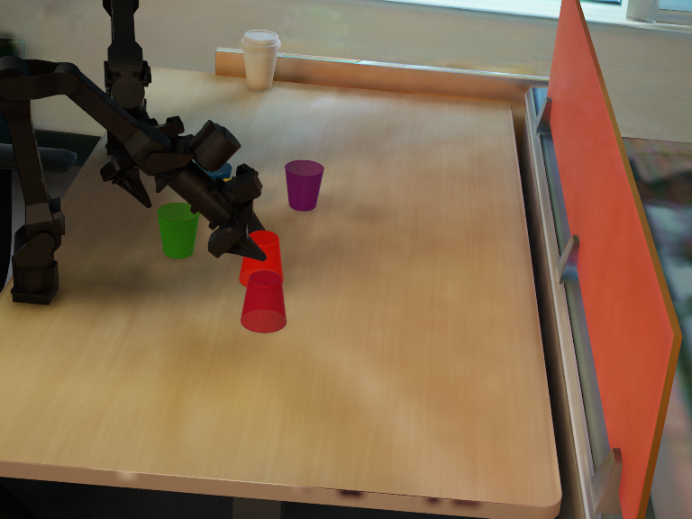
Going straight from the paper cup at <263, 77> to the green plastic cup at <181, 243> covers 2.9 ft.
The distance from the camera to the dark red plastic cup at <257, 311> is 6.5 ft.
Of the green plastic cup at <181, 243> and the paper cup at <263, 77>, the camera is farther from the paper cup.
Measured from the camera, the spot at <36, 85> is 6.0 ft away.
Measured from the camera, the farther of the spot at <102, 185> and the spot at <149, 393> is the spot at <102, 185>.
The purple plastic cup at <303, 175> appears at a camera distance of 8.0 ft.
The distance separating the dark red plastic cup at <257, 311> and the purple plastic cup at <303, 175> is roughly 1.7 ft.
